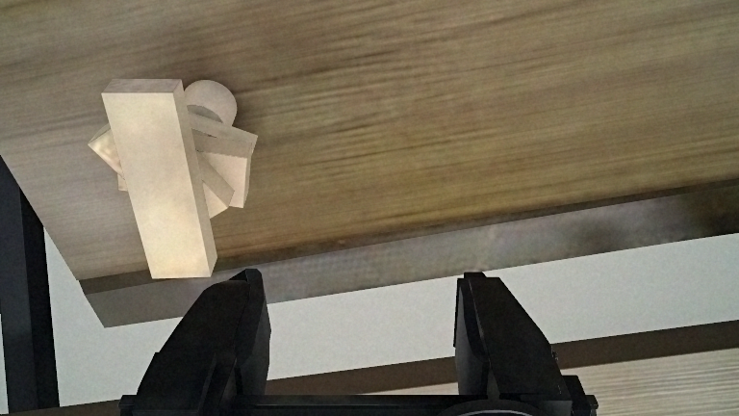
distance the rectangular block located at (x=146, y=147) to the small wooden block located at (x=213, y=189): 4 centimeters.
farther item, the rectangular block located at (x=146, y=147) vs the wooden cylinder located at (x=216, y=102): The wooden cylinder.
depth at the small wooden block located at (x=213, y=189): 30 centimeters.
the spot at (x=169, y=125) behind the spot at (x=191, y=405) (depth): 14 centimeters.
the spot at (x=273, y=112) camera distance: 36 centimeters.
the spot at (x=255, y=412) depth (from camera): 14 centimeters.
